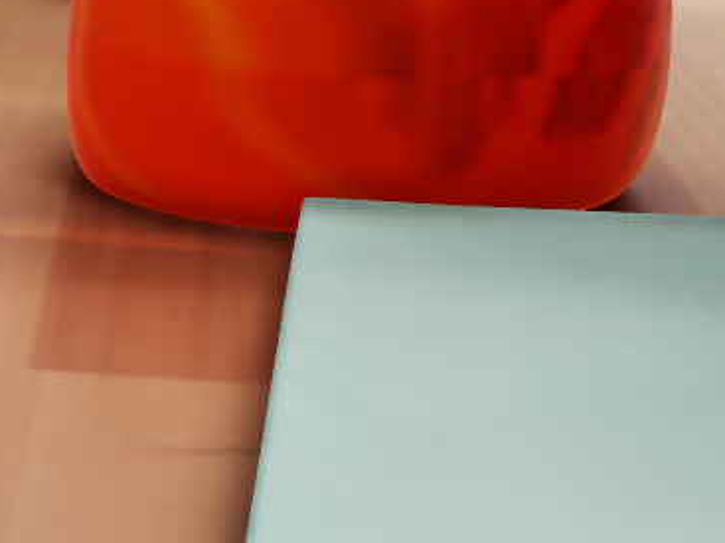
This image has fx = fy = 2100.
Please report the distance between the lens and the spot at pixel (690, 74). ~10.3 inches.
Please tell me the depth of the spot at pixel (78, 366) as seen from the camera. ~5.7 inches.
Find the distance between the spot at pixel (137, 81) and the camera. ~7.0 inches.
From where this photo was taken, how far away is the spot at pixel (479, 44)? ~7.1 inches.
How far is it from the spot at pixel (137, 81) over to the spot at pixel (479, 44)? ~1.2 inches.
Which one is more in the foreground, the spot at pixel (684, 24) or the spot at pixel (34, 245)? The spot at pixel (34, 245).
